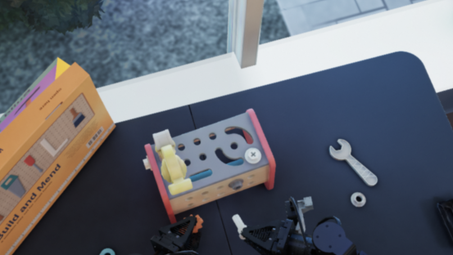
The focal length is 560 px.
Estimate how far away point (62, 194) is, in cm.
129.6
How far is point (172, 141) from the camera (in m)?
1.08
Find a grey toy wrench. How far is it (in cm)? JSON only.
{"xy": [342, 156], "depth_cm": 131.1}
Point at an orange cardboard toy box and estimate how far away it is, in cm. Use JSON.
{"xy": [19, 163], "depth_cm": 105.2}
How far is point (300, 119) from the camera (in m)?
1.35
